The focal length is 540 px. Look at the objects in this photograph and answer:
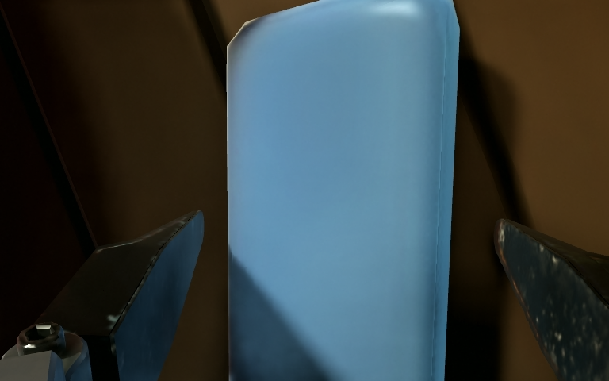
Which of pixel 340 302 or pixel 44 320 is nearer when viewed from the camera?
pixel 44 320

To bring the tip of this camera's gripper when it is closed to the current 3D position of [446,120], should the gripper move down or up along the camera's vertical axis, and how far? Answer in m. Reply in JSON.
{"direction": "up", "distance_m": 0.021}

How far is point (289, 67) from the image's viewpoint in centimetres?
10.8

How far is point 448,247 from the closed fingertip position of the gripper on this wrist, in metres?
0.029

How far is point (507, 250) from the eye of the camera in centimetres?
12.1

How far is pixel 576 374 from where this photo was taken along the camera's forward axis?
0.292ft

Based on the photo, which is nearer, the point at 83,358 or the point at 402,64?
the point at 83,358

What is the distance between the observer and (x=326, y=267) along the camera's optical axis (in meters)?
0.109

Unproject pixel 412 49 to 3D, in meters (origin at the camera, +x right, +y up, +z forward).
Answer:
(0.021, 0.027, 0.103)

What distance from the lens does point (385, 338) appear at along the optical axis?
10.7 cm

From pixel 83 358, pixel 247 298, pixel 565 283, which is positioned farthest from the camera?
pixel 247 298

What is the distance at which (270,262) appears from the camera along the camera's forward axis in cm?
11.2

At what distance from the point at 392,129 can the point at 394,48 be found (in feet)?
0.051

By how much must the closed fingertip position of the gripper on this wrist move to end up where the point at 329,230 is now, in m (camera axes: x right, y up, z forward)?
(-0.006, -0.001, -0.025)

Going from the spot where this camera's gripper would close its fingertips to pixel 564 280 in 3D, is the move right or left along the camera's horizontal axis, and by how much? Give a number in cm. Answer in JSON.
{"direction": "right", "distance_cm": 3.5}

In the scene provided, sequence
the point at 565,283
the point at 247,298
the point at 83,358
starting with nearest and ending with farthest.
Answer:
the point at 83,358
the point at 565,283
the point at 247,298

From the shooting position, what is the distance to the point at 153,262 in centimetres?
9.1

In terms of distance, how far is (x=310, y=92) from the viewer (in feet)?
0.353

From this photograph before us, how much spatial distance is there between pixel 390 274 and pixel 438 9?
0.052 m

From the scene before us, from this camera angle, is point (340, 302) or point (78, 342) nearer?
point (78, 342)

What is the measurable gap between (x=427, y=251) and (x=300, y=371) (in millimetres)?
36

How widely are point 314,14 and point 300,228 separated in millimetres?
43

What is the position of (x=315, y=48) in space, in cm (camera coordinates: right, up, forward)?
(0.2, 2.8, 10.7)

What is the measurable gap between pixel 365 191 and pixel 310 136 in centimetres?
1.6

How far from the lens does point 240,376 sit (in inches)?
4.61

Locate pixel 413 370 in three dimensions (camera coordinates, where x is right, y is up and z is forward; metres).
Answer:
(0.022, -0.036, 0.107)
